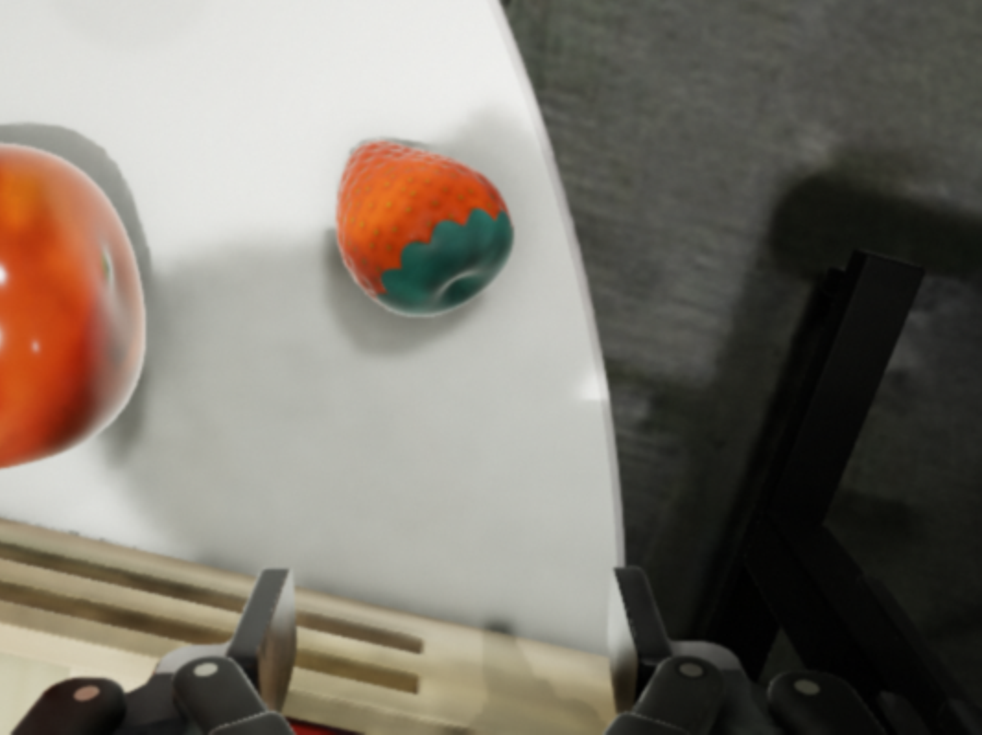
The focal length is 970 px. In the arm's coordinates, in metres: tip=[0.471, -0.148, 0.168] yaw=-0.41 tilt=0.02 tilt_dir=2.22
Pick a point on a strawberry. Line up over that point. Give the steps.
Strawberry: at (461, 234)
Where the gripper would land: (459, 473)
Error right in the image ≈ 0.002 m
Error up in the image ≈ 0.076 m
Image right, in the arm's axes = (cos(yaw), sin(yaw)) = (cos(-0.41), sin(-0.41)) = (0.917, -0.399)
Image up, in the arm's axes = (-sin(yaw), cos(yaw)) = (0.399, 0.917)
Move = error right × image right + error up × image up = 0.002 × (0.917, -0.399) + 0.076 × (0.399, 0.917) = (0.032, 0.069) m
New position = tip + move = (0.471, -0.148) + (0.032, 0.069) = (0.503, -0.079) m
Length of the move = √(0.032² + 0.069²) = 0.076 m
Lined up before the move (within 0.02 m)? 0.076 ≥ 0.02, so no
